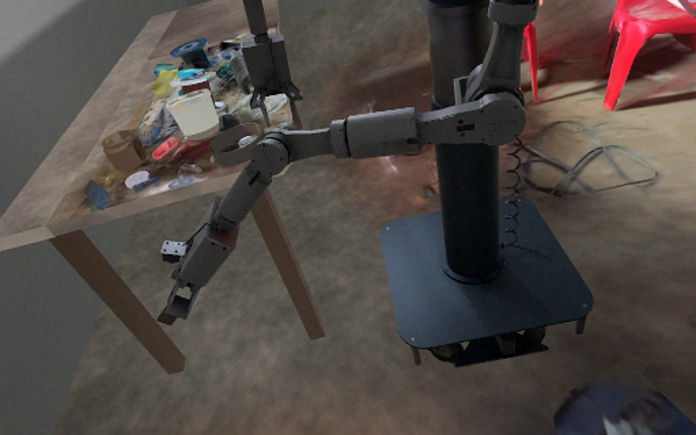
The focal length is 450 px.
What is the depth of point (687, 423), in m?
0.991
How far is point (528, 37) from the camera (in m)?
2.264
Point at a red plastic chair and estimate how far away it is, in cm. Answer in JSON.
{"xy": [649, 19], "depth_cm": 200.3}
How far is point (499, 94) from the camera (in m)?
0.529
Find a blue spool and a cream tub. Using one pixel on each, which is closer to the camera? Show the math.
Blue spool: at (196, 57), depth ≈ 149.4 cm
Cream tub: at (195, 121), depth ≈ 112.7 cm
Compare the depths: 112.7 < 149.4
Answer: cream tub
